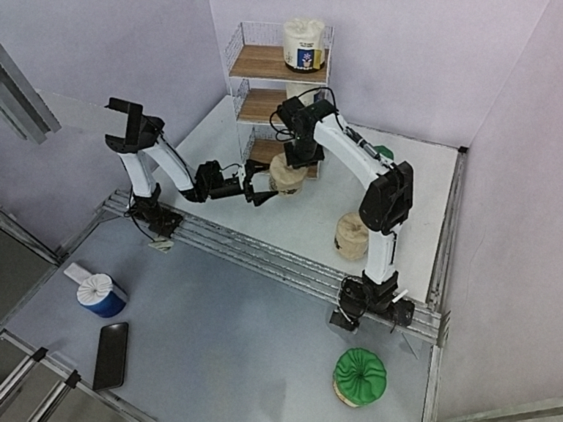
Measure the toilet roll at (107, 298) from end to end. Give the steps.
Actual span ≈ 13.8 cm
Edge pixels: (82, 282), (123, 309)
Span in the image = √((123 - 82)² + (309 - 282)²) = 49 px
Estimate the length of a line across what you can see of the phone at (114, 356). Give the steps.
Actual span ≈ 8.4 cm
Edge pixels: (96, 355), (125, 358)
Span in the image = √((125 - 96)² + (358 - 355)²) = 29 px
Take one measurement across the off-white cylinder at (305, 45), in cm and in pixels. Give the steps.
Actual span ≈ 11.4 cm
Edge pixels: (283, 45), (323, 45)
Span in the image = 323 - 283 = 40 px
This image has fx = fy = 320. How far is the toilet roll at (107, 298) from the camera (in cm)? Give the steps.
Distance = focal length × actual span / span in the image = 320 × 13.8 / 49 = 90.1 cm
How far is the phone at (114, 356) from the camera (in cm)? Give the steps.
Distance = focal length × actual span / span in the image = 320 × 8.4 / 29 = 92.7 cm
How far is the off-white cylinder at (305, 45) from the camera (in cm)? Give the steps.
Distance = focal length × actual span / span in the image = 320 × 11.4 / 40 = 91.2 cm
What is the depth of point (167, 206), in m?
1.224
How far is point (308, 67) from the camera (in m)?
0.929
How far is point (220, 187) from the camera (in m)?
0.963
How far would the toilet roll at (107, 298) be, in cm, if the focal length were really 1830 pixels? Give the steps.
Distance = focal length × actual span / span in the image = 1830 × 13.8 / 49 = 515.4 cm
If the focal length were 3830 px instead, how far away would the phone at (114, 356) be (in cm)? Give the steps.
Distance = focal length × actual span / span in the image = 3830 × 8.4 / 29 = 1109.4 cm
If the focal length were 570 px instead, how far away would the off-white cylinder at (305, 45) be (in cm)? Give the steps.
Distance = focal length × actual span / span in the image = 570 × 11.4 / 40 = 162.4 cm
